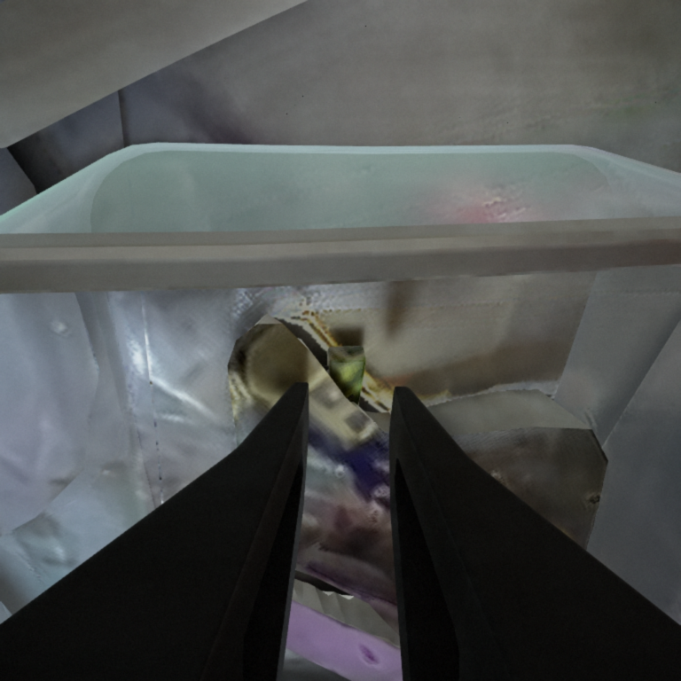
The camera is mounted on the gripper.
Looking down the gripper's axis, the fingertips are behind the point at (128, 360) by 1.0 centimetres.
From the end effector fingertips to the point at (204, 325) it is 3.7 centimetres.
Along where the gripper points, the separation between its tips and the point at (307, 332) is 1.6 centimetres.
To bring the tool in line with the point at (307, 332), nudge it left.
